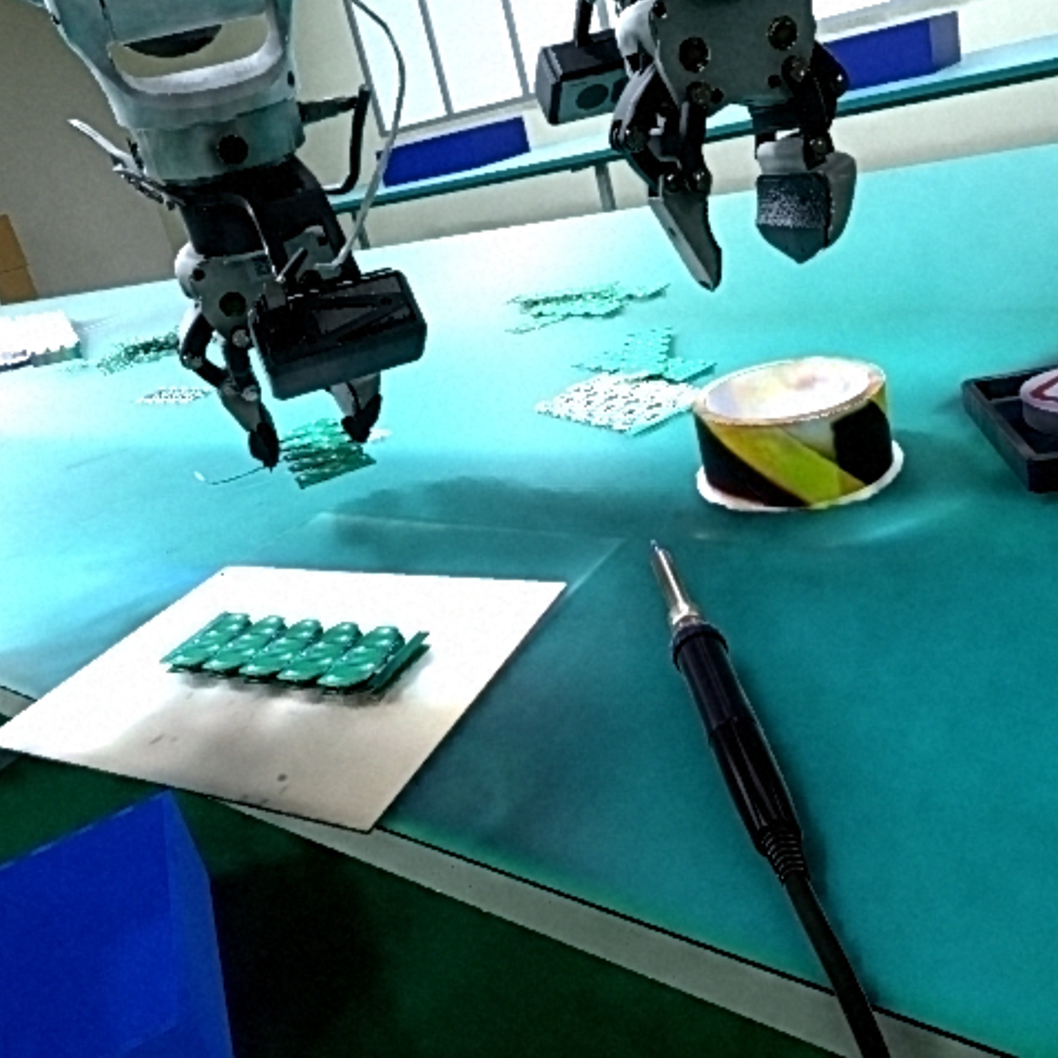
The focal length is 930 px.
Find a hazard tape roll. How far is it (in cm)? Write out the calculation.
Location: (786, 459)
Endpoints: (699, 445), (889, 424)
Apparent span = √((889 − 699)² + (445 − 424)²) = 191 px
True span ≈ 8.4 cm
Distance from the camera = focal length × true span / apparent span = 930 × 8.4 / 191 = 40.9 cm
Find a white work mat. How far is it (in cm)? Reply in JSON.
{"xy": [213, 727], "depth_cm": 35.0}
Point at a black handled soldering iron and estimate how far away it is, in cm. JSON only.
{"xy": [742, 729], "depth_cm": 26.0}
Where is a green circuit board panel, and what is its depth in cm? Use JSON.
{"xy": [341, 452], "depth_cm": 48.3}
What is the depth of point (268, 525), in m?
0.541
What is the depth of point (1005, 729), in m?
0.259
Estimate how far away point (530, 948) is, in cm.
112.7
